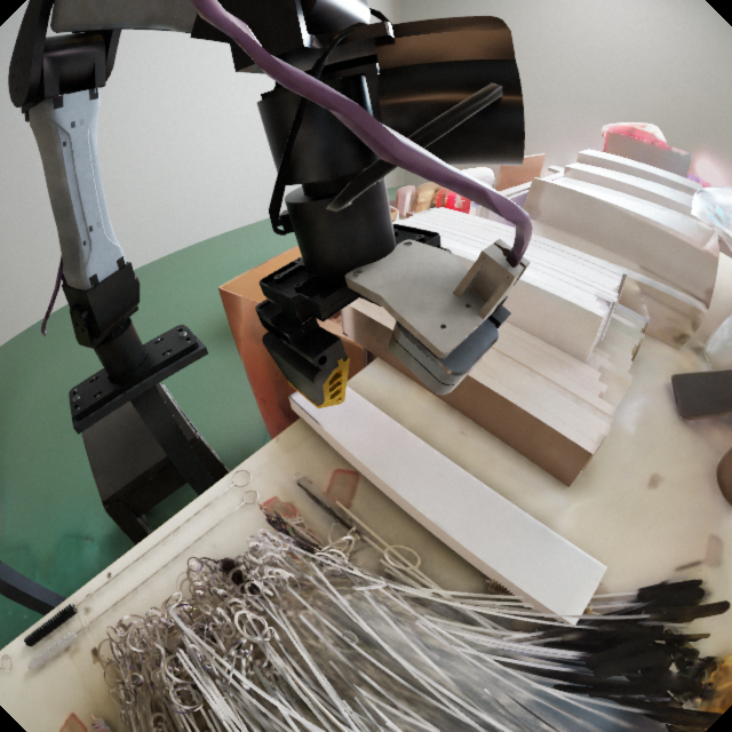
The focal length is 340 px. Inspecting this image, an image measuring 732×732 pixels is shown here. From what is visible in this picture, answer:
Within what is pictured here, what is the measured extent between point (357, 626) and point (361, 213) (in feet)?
0.715

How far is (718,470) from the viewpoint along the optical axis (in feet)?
0.708

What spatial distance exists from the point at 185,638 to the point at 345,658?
3.39 inches

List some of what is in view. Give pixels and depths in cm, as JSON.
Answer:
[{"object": "long rectangular box", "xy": [363, 430], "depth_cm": 29.4}, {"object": "black rectangular block", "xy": [693, 400], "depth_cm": 28.7}]

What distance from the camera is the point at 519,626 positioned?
160 millimetres

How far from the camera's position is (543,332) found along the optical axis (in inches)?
12.85

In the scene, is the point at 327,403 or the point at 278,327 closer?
the point at 278,327

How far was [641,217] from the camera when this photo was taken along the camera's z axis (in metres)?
0.396

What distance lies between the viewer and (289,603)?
0.167 metres

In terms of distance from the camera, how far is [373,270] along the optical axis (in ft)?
0.566

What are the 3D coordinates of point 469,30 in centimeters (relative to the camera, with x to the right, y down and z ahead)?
(4.2, -13.5, 8.7)

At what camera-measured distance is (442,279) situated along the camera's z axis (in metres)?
0.163

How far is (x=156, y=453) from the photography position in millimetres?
617

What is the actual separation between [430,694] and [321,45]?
305 mm

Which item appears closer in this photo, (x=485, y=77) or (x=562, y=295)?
(x=485, y=77)

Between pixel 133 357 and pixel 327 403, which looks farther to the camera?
pixel 133 357

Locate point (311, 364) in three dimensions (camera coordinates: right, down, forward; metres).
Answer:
(-0.030, -0.001, 0.191)

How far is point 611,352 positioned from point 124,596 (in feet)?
1.687
